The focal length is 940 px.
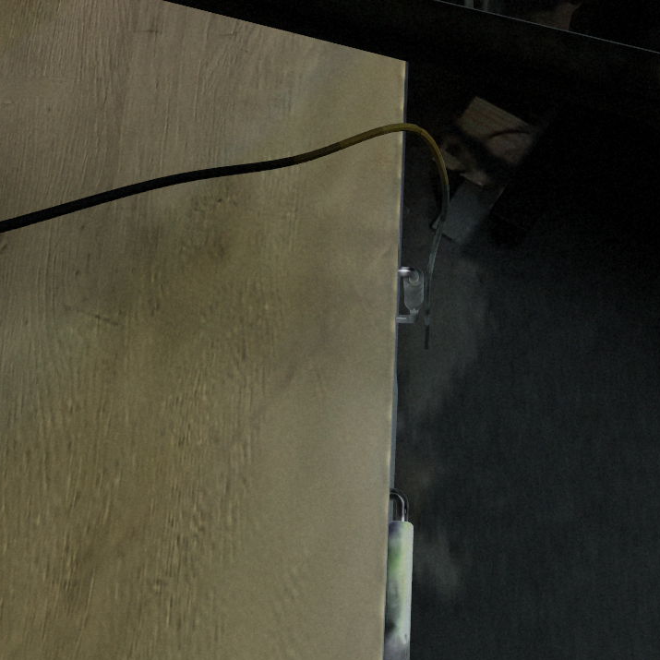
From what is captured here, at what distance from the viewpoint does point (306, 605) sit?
59.2 cm

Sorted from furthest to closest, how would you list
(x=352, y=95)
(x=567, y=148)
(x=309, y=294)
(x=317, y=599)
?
(x=567, y=148) > (x=352, y=95) > (x=309, y=294) > (x=317, y=599)

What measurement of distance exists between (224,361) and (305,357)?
55 mm

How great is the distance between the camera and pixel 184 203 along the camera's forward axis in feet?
2.240

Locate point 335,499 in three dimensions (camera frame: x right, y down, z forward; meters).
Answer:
(0.003, 0.109, 0.609)

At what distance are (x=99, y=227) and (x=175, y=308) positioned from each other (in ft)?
0.292

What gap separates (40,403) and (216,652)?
0.672 feet

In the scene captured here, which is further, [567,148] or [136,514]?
[567,148]

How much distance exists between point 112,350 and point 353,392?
171 millimetres

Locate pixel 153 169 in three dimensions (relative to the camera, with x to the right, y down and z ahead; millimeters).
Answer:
(-131, -120, 694)

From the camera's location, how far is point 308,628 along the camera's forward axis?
587 millimetres

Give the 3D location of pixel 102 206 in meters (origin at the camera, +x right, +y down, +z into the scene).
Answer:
(-0.169, -0.091, 0.688)

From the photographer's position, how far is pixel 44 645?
0.598 metres

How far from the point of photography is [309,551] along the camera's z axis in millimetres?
601

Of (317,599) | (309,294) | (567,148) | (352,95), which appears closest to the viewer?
(317,599)

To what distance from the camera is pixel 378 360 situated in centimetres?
63.4

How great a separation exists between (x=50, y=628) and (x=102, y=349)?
18.4cm

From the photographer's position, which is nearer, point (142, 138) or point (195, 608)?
point (195, 608)

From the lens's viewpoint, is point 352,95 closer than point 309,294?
No

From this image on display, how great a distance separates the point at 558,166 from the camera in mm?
1543

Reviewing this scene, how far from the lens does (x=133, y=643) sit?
0.594m

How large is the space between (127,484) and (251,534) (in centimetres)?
9.0

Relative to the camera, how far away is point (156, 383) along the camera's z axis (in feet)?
2.110
